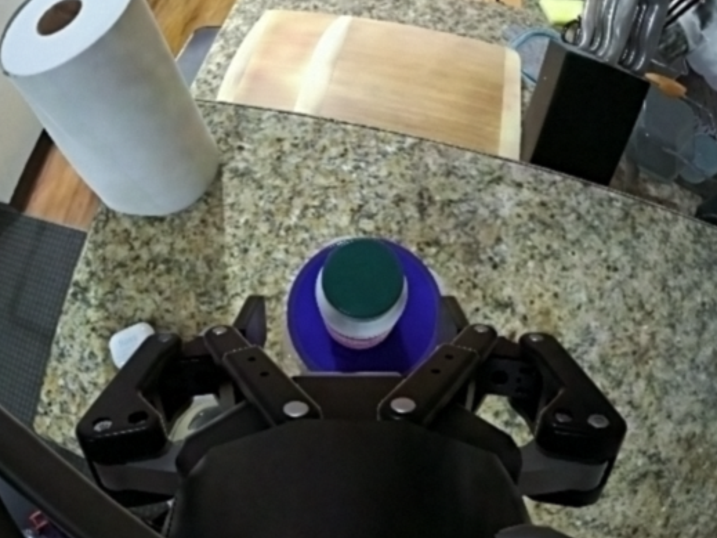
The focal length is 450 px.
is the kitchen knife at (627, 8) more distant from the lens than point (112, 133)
yes
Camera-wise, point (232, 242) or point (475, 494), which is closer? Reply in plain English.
Going with point (475, 494).
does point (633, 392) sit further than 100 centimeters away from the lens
no
